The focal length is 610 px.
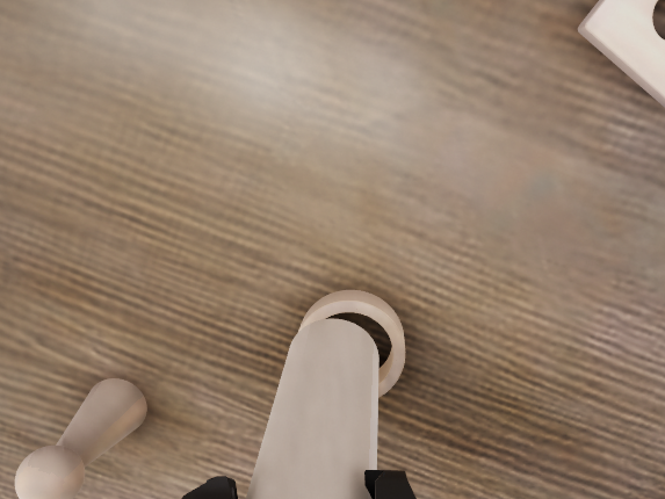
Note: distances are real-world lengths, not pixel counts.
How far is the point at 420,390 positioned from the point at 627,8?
15.3 centimetres

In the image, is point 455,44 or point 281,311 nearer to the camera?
point 455,44

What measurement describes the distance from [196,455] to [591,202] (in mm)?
184

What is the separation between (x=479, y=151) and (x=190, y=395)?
0.481ft

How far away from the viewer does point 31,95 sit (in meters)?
0.226

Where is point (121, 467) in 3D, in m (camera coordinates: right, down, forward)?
(-0.087, 0.090, 0.255)

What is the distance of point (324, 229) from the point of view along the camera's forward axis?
8.94 inches

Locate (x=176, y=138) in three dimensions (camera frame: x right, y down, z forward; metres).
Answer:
(-0.056, -0.040, 0.225)

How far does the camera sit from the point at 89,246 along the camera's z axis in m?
0.236

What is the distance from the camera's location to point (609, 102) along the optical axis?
209mm

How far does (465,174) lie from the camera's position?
0.219m

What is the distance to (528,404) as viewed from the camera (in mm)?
235

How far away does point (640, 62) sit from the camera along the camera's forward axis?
0.197 metres

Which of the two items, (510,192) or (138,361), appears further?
(138,361)

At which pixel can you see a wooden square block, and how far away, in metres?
(626, 27), 0.195 metres

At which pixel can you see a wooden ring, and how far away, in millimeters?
(329, 308), 217 millimeters

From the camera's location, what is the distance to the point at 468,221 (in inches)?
8.74

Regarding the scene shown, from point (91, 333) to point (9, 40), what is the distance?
0.109 m
